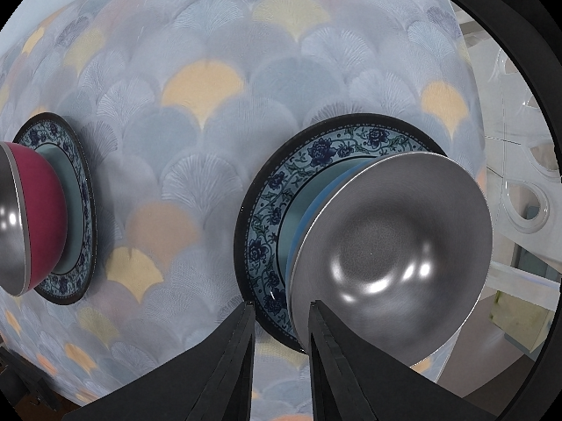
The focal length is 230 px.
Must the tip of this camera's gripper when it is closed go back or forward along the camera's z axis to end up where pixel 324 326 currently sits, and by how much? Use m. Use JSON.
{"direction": "back", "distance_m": 0.028}

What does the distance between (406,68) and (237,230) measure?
0.586 feet

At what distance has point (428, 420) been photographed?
2.1 cm

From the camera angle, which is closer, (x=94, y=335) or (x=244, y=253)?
(x=244, y=253)

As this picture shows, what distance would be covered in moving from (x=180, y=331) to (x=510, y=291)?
32.8 cm

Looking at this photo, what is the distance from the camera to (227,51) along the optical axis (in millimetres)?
134

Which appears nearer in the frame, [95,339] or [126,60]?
[126,60]

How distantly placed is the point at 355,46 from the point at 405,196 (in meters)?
0.119

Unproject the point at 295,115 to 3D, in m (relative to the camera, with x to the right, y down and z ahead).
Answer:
(0.010, -0.063, 0.144)

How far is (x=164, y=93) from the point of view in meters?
0.136

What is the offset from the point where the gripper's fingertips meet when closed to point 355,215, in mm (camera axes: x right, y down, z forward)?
(46, -40, 48)

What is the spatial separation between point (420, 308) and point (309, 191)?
0.114m

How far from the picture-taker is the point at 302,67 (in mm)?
139

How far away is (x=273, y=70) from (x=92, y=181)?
16.4 centimetres

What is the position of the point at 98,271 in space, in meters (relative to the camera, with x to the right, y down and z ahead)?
(-0.159, 0.053, 0.151)

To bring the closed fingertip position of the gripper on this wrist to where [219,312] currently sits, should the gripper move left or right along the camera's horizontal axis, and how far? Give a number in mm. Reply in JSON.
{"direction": "left", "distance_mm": 48}

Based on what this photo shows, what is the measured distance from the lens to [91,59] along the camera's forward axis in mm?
124

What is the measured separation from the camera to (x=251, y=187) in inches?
5.03

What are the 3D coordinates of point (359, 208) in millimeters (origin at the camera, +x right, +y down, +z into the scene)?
(49, -1, 136)

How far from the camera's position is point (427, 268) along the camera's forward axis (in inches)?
5.38

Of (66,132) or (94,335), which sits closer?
(66,132)

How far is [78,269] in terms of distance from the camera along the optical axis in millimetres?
141

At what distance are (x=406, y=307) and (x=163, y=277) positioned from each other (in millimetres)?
179

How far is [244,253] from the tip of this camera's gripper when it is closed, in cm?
5.4

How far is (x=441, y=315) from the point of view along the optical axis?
11.6 cm
